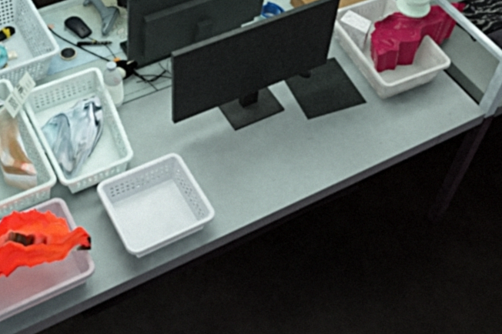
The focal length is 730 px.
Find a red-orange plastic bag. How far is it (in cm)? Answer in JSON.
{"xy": [45, 236], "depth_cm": 196.7}
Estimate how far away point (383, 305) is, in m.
2.86
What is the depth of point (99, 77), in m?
2.49
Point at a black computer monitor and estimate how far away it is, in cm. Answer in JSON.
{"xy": [179, 18], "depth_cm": 246.2}
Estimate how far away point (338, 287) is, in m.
2.91
